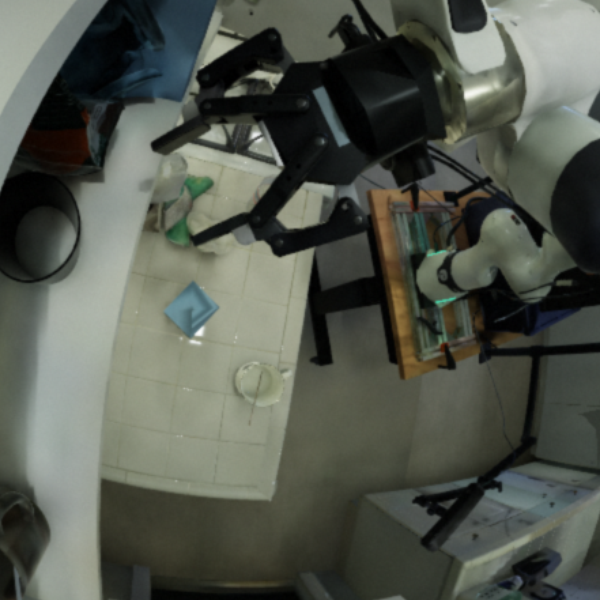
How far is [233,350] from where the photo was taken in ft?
2.576

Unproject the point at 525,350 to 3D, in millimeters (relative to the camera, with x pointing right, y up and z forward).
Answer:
(724, -183, 984)

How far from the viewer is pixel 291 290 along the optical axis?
0.844m

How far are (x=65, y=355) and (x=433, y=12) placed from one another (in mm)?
363

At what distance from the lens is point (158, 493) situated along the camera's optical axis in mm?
1490

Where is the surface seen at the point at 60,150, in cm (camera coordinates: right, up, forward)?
(-18.2, 10.6, 20.8)

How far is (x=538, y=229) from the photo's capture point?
38.85 inches

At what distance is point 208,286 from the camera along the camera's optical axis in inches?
30.59

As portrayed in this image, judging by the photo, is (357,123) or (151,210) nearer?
(357,123)

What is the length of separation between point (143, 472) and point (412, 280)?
90.1cm

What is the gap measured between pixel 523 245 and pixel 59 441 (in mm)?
869

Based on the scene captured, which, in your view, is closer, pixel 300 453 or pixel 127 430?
pixel 127 430

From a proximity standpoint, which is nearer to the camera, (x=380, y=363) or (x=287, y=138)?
(x=287, y=138)

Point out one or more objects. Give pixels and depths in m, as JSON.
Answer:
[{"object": "white mug", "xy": [271, 395], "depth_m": 0.741}, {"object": "black cup-like pot", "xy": [26, 192], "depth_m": 0.239}]

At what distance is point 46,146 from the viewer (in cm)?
20.2

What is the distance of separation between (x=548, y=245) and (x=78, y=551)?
88.7cm

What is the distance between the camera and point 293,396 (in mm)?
1769

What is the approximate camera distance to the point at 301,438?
1763 millimetres
